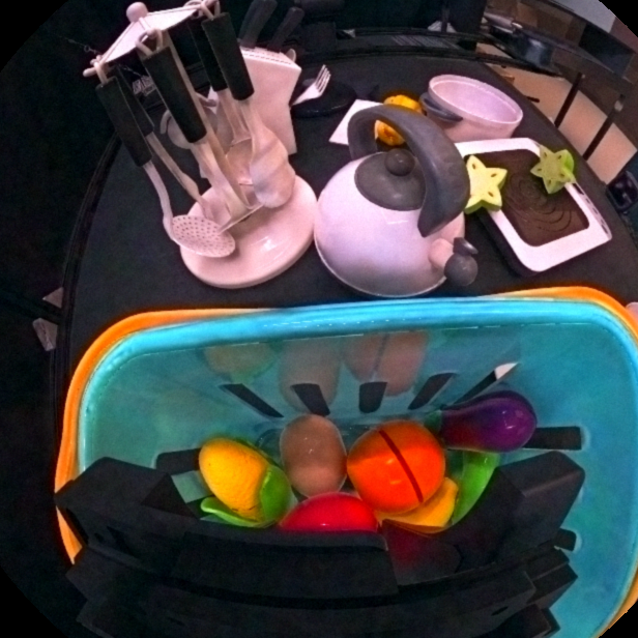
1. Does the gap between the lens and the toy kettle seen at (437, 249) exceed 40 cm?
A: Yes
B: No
B
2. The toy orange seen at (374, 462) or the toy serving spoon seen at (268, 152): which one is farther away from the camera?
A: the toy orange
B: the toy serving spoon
B
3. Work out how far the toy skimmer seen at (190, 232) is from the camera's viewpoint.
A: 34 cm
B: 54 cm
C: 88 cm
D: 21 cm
D
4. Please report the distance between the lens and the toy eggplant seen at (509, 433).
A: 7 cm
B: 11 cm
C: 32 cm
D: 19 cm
B
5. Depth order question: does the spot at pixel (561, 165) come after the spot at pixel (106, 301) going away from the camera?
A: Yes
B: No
B
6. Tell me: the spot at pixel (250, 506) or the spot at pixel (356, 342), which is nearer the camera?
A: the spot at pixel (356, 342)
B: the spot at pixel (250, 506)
A
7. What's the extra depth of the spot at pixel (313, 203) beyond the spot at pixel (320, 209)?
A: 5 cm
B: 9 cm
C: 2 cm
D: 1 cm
A
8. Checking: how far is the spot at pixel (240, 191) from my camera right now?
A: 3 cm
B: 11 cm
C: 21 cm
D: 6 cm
C
